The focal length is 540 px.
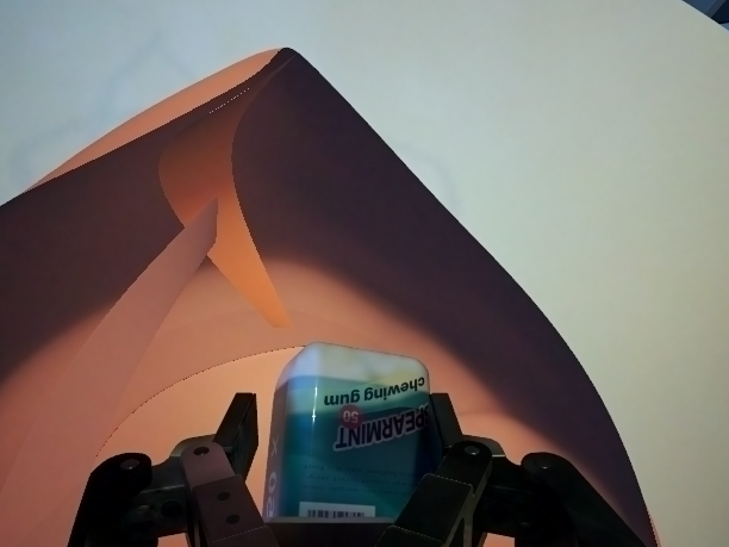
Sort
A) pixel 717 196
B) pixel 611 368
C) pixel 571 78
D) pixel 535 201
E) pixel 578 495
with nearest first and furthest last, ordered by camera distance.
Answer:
pixel 578 495 < pixel 611 368 < pixel 535 201 < pixel 717 196 < pixel 571 78

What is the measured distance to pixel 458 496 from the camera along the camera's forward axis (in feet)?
0.411

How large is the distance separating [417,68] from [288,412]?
9.86 inches

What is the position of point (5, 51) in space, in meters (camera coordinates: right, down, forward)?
(-0.196, -0.121, 0.292)

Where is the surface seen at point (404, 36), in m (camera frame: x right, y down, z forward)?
(0.027, -0.159, 0.361)

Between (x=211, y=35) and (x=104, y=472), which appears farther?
(x=211, y=35)

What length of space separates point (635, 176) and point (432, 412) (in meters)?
0.242

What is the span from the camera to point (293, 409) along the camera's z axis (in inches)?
7.30

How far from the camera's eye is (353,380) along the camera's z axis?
193mm

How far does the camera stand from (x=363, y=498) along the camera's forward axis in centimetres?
17.8

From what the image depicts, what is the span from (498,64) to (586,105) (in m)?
0.065

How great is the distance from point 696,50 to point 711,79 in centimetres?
3.1

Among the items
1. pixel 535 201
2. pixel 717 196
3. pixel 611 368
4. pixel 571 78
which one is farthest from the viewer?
pixel 571 78

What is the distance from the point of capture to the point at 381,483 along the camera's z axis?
18.2 centimetres

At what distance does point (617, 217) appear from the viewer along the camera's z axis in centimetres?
32.1

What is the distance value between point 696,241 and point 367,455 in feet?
0.838

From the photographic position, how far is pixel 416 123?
326 millimetres

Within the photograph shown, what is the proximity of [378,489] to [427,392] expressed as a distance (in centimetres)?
4.1

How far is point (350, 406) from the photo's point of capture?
0.620 feet

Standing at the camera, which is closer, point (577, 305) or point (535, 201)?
point (577, 305)

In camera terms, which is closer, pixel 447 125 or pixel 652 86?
pixel 447 125

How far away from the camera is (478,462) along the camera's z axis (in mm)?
146

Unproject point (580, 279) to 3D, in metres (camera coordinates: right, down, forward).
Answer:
(0.118, 0.003, 0.294)
